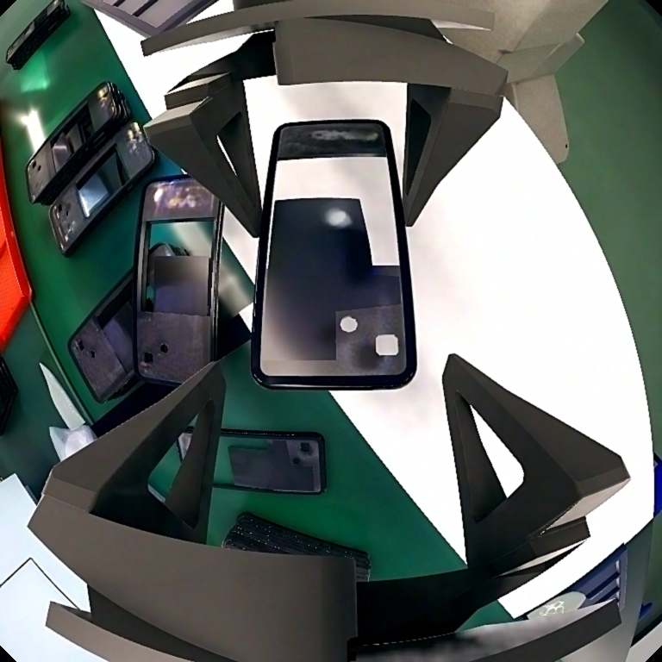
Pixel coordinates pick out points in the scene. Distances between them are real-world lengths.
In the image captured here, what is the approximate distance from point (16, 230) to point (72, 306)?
7.62 inches

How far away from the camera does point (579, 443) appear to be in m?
0.05

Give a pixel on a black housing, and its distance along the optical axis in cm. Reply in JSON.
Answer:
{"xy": [333, 250], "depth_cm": 14.2}

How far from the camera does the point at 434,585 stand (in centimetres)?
6.6

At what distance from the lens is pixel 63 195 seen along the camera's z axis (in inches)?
9.96

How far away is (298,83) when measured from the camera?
70 millimetres

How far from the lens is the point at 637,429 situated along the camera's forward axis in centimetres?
26.5

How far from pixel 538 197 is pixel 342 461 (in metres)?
0.33

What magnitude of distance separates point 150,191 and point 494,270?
0.30 m

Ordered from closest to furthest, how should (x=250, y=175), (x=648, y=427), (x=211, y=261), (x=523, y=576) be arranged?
(x=523, y=576) → (x=250, y=175) → (x=211, y=261) → (x=648, y=427)

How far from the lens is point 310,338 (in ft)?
0.43

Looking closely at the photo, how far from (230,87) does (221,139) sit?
2.7 centimetres

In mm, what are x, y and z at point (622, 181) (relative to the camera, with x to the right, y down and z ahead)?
(1328, -680, 871)

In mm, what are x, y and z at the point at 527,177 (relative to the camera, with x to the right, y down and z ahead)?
(192, -150, 240)

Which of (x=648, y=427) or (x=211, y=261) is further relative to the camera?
(x=648, y=427)

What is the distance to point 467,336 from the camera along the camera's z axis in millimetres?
264

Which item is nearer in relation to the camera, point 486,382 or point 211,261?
point 486,382

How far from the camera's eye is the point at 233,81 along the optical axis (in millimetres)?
99
